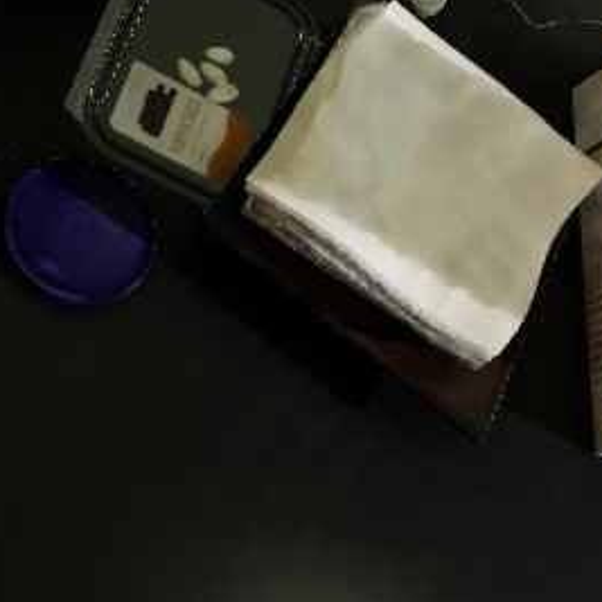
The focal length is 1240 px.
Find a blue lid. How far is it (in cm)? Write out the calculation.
Location: (77, 224)
Edge pixels: (0, 232), (155, 232)
Size in the image = 155 - 0 = 155 px
True size ≈ 9.0 cm
Distance from the camera = focal length × true size / size in the image = 1240 × 9.0 / 155 = 72.0 cm
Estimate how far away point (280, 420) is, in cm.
75.3
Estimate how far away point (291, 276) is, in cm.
74.3
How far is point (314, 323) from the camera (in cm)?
78.6
